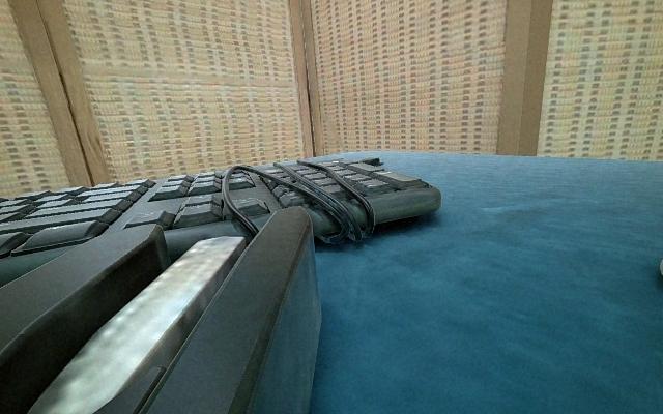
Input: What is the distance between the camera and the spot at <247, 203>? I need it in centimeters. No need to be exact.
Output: approximately 13cm
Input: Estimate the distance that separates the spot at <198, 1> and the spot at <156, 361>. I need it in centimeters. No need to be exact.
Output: approximately 76cm
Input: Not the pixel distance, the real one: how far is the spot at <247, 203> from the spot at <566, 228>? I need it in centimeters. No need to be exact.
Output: approximately 14cm
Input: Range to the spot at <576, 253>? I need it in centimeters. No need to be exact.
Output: approximately 11cm
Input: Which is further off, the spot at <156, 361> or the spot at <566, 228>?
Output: the spot at <566, 228>
